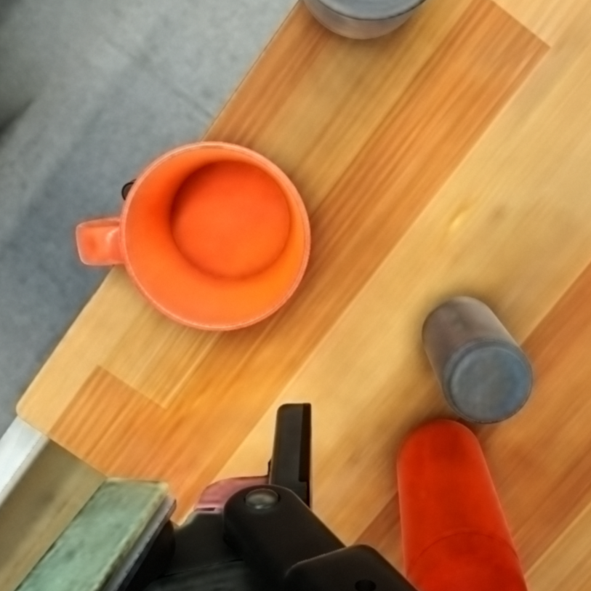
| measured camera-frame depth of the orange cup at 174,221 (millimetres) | 276 |
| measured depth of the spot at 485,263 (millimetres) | 279 |
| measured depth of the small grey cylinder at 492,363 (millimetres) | 229 |
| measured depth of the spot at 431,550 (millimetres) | 217 |
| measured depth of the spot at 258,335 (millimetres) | 289 |
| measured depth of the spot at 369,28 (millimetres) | 225 |
